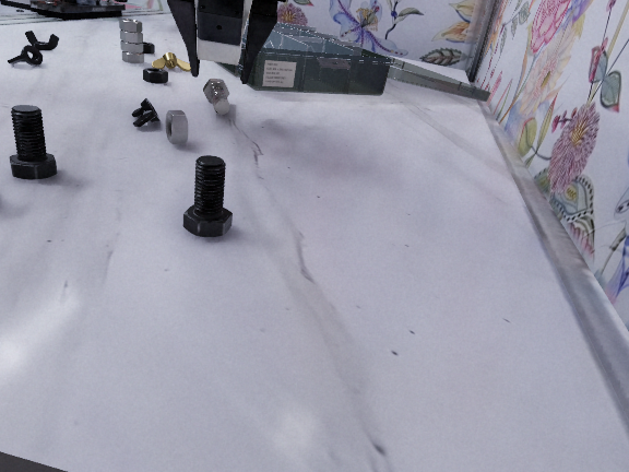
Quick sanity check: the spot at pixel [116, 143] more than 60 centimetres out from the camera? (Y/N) N
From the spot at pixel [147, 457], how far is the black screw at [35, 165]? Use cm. ~21.0 centimetres
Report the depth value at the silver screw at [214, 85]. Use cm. ~48.8 centimetres
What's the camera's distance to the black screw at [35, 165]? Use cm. ~28.4 centimetres
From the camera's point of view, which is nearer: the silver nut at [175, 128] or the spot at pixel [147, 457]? The spot at pixel [147, 457]
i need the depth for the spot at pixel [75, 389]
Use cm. ~15.9 centimetres
